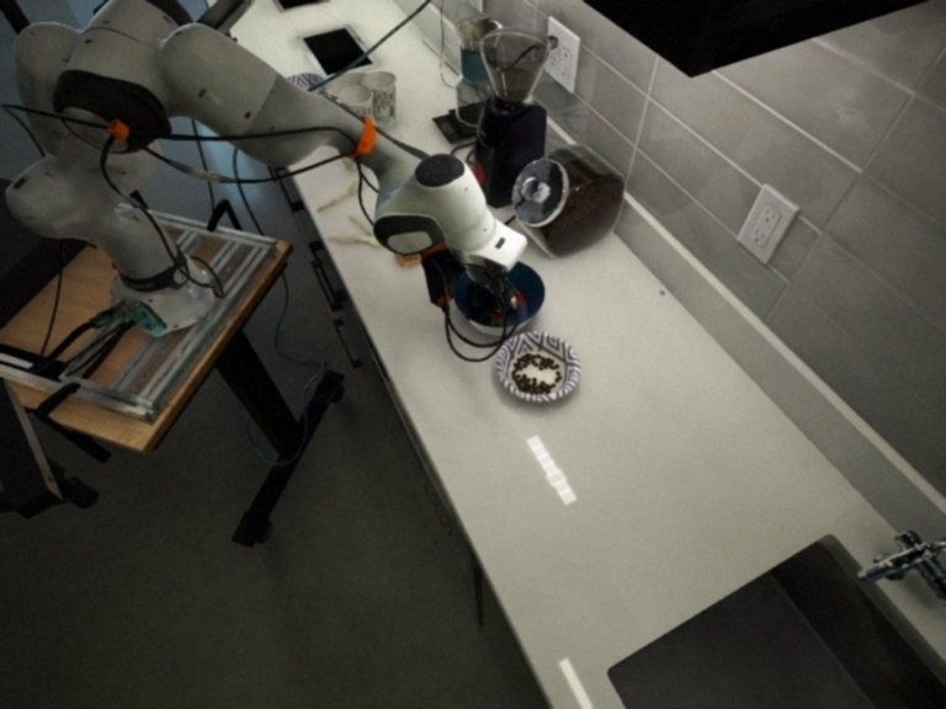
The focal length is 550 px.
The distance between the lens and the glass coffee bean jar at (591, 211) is 108.0 cm.
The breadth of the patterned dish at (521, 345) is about 14.9 cm.
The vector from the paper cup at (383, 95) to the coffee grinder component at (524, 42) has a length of 49.5 cm.
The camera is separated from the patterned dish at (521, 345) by 102.3 cm.
